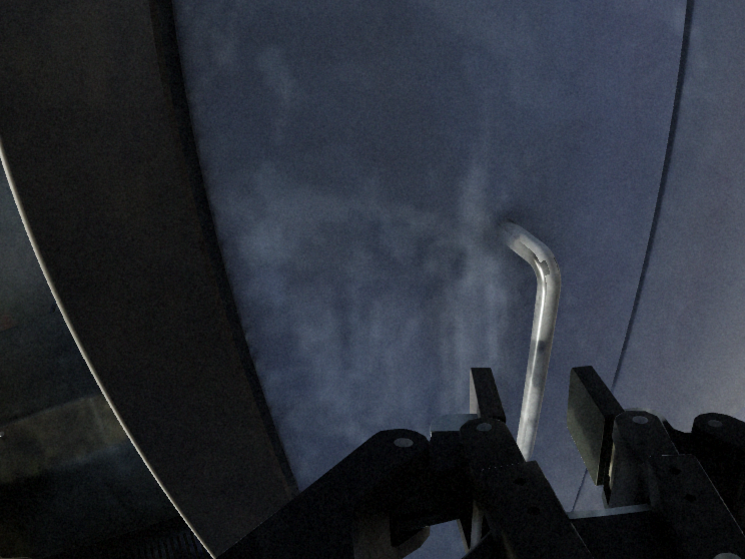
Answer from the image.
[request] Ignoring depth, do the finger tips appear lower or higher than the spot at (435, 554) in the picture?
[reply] In the picture, the finger tips appear higher than the spot at (435, 554).
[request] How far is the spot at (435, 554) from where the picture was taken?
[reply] Roughly 10.6 inches.
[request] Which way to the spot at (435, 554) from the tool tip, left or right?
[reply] Left, as far as I can tell.
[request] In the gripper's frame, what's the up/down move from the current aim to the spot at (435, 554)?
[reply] Should be 5.5 inches down.
